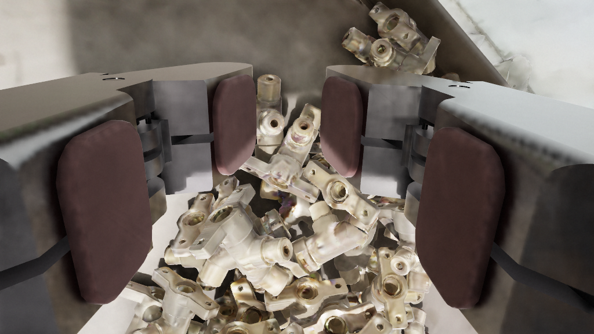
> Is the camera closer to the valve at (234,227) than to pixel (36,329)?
nope
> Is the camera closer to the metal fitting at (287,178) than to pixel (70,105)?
nope
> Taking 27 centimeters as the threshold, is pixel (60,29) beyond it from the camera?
nope
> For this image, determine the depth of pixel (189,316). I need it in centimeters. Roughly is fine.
16
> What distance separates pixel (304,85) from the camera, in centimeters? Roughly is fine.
19
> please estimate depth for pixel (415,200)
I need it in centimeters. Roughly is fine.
10
